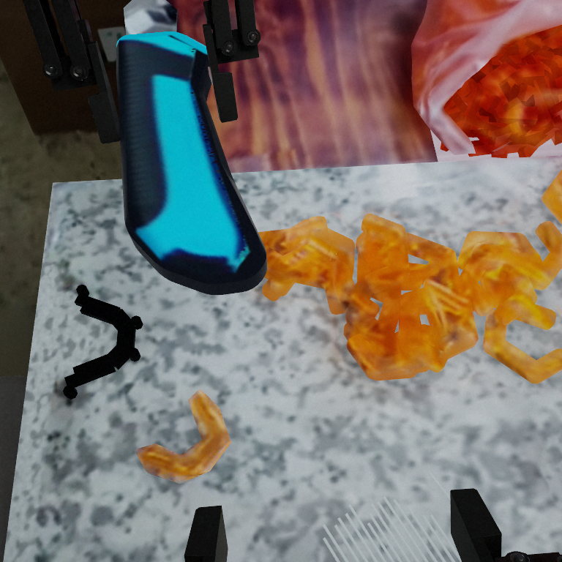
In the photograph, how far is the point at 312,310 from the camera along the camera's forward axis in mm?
299

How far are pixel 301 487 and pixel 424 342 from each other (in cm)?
8.3

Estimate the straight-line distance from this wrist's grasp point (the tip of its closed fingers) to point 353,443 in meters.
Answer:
0.097

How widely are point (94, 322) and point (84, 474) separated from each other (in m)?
0.070

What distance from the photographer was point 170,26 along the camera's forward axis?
285 millimetres

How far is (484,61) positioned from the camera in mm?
342

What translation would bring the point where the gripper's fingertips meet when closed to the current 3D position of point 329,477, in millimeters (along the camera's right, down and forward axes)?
(5, 15, 89)

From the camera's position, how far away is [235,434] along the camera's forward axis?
270 millimetres

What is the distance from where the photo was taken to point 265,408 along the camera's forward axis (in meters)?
0.276

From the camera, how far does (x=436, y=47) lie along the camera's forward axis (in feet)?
1.233

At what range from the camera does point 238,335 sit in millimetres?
292

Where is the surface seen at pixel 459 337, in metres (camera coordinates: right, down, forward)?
(0.083, 0.026, 0.284)

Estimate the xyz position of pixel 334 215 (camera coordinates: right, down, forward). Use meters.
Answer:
(0.028, -0.034, 0.324)

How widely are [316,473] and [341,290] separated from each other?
8.5cm

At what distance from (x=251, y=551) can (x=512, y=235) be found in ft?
0.648

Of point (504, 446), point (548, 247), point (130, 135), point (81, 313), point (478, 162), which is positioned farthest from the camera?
point (478, 162)

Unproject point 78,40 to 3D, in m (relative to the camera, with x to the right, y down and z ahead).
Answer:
(-0.077, -0.092, 0.235)

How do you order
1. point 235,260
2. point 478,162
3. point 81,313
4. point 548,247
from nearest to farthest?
point 235,260
point 81,313
point 548,247
point 478,162

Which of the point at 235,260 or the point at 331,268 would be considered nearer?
the point at 235,260

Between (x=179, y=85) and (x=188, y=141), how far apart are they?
31 mm

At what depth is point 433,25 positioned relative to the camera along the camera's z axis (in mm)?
402

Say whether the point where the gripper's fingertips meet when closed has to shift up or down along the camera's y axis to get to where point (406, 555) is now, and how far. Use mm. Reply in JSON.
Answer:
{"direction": "down", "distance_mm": 42}

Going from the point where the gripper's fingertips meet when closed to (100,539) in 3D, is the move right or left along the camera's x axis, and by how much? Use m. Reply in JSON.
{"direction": "left", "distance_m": 0.089}

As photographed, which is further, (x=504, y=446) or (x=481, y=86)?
(x=481, y=86)

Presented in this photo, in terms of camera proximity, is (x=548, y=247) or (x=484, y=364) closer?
(x=484, y=364)

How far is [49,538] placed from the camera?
249mm

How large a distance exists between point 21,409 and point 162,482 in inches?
22.43
